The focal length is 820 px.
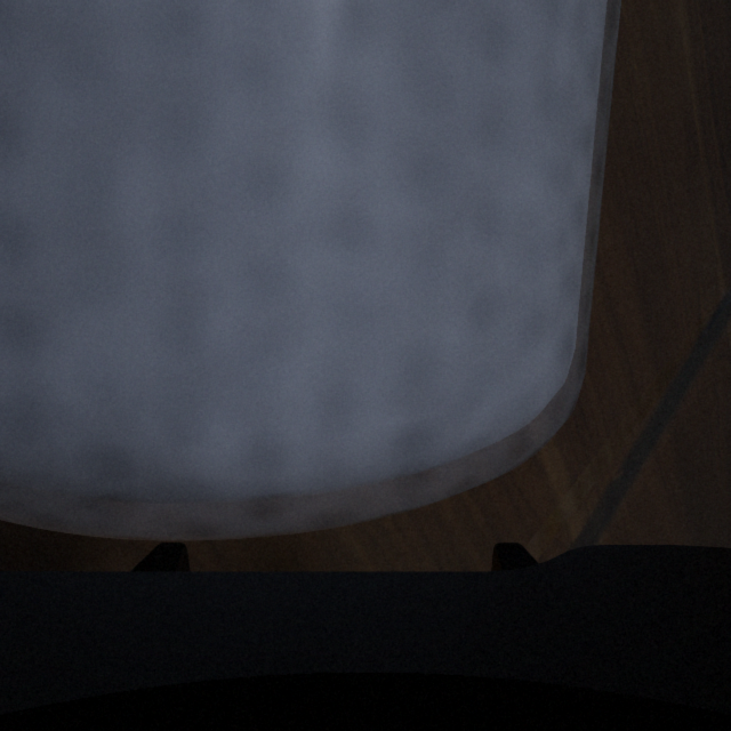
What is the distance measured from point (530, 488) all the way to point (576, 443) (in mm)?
37

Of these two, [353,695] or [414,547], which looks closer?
[353,695]

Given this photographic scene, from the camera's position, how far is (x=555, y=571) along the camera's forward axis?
2.2 centimetres

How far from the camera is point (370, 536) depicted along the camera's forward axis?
0.27m

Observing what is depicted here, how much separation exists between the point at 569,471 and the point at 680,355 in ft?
0.36

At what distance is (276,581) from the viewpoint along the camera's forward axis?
0.070 feet

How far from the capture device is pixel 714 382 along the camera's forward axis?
0.47m

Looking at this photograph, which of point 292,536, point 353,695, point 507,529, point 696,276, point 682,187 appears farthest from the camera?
point 696,276

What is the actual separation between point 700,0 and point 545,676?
16.63 inches

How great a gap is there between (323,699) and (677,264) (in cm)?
41.9

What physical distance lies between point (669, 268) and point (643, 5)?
0.12 meters

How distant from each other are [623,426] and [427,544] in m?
0.14

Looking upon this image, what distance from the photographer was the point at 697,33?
0.38 m

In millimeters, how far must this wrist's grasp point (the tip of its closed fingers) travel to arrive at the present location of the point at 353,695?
115

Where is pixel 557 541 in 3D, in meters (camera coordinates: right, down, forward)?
(0.086, 0.079, 0.367)

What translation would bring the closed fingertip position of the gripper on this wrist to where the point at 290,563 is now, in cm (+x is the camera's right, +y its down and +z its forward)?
(-1.9, 2.7, 11.3)

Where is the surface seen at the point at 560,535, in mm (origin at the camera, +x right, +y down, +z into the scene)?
(87, 76, 368)

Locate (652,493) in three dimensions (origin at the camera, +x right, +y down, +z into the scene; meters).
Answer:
(0.152, 0.068, 0.434)

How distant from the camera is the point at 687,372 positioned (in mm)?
439

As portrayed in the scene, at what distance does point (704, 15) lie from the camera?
1.240 ft

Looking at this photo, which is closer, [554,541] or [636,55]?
[636,55]

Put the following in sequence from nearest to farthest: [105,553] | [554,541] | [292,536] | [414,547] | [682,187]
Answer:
1. [105,553]
2. [292,536]
3. [414,547]
4. [554,541]
5. [682,187]

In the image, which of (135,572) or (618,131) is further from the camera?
(618,131)

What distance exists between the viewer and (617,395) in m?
0.38

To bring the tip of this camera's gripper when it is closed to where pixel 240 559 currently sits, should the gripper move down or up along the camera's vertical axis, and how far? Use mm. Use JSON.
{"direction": "down", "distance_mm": 22}

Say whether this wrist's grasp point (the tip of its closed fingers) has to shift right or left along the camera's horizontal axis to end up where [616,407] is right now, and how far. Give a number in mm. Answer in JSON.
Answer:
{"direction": "right", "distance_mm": 121}

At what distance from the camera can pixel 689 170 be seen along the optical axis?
0.40 m
